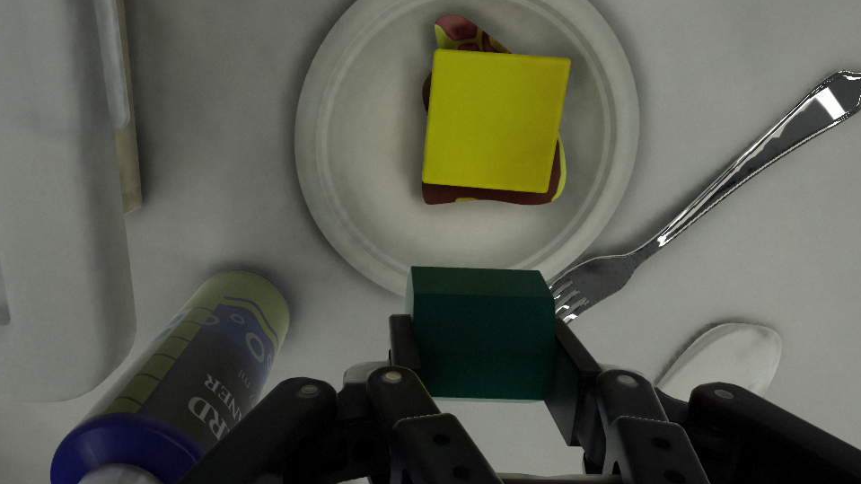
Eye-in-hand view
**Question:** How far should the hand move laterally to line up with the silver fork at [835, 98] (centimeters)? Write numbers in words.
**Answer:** Eighteen centimetres right

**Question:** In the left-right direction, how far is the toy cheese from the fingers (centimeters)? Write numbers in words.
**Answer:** Two centimetres right

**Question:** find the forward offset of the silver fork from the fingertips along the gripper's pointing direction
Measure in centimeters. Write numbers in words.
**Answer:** Eleven centimetres

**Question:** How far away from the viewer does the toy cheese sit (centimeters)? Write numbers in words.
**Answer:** Twenty-four centimetres

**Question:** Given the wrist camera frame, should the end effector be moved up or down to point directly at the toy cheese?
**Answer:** Up

